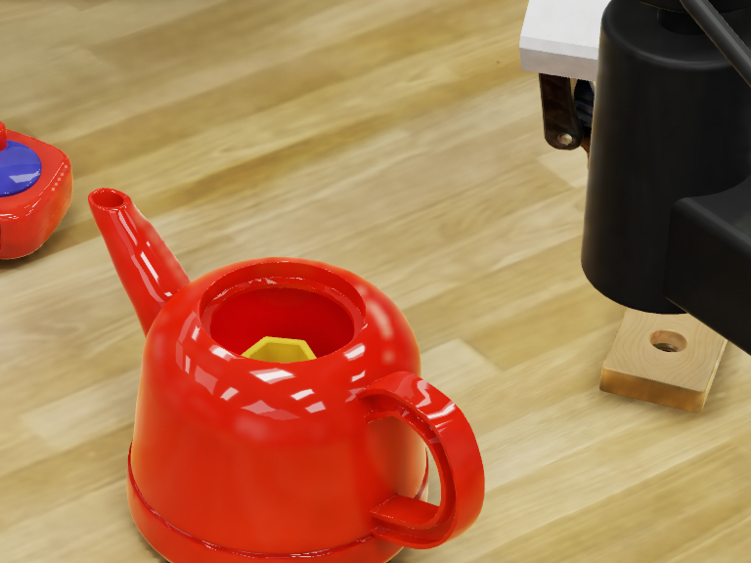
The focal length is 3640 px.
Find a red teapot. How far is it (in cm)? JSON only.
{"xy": [313, 437], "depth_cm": 125.7}
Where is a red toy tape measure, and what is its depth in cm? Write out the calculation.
Position in the image: (4, 193)
Endpoints: (3, 123), (3, 259)
Apparent size = 259 - 123 = 136 px
Real size ≈ 5.5 cm
Depth = focal length × real size / apparent size = 3640 × 5.5 / 136 = 147.2 cm
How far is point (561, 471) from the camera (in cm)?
135.6
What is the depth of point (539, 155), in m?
1.524
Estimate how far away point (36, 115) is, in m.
1.530
